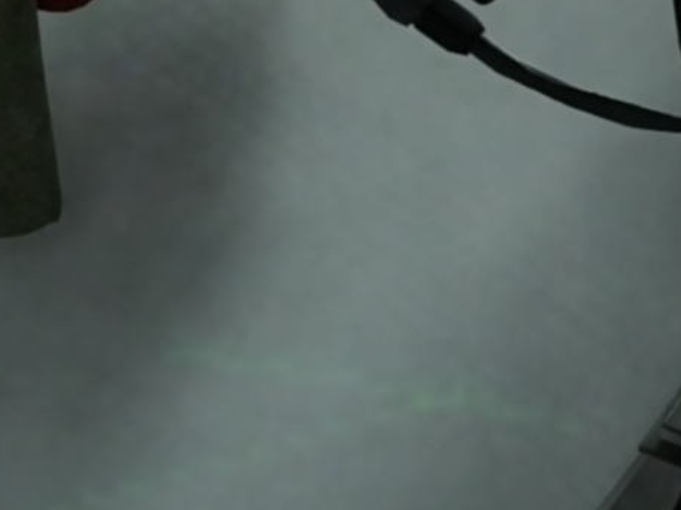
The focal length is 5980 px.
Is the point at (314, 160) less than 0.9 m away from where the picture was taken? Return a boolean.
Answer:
False
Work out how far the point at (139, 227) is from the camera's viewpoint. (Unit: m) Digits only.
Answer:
1.50
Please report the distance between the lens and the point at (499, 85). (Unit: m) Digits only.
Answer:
1.50
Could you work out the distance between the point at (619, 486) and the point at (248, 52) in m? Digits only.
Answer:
0.14
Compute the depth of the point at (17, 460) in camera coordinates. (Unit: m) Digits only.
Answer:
1.48
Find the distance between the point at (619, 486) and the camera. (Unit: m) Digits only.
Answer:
1.48
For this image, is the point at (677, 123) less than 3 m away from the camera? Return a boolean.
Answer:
True
